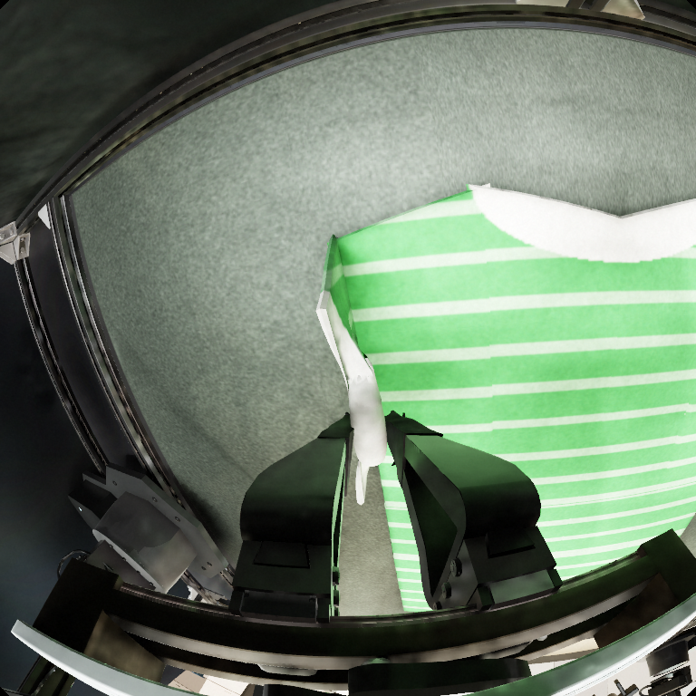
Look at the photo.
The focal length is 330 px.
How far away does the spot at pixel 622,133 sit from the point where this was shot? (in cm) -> 10.9 centimeters
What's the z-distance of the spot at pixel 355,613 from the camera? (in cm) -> 38.7 centimeters
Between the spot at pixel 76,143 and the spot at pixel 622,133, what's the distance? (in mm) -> 381 millimeters
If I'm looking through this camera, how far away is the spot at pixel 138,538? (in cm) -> 28.8 centimeters
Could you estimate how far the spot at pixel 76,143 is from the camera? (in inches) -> 6.9 inches
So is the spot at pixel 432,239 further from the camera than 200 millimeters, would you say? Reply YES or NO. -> NO
